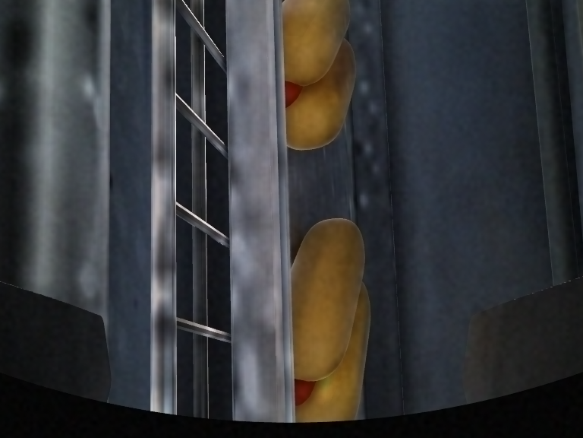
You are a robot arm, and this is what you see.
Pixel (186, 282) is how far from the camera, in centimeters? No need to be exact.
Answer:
around 31 centimeters
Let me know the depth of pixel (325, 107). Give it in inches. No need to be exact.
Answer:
around 8 inches
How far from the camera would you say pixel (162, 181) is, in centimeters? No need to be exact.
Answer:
around 14 centimeters
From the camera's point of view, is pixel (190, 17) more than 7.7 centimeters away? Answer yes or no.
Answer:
yes
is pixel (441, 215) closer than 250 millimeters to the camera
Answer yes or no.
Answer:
no
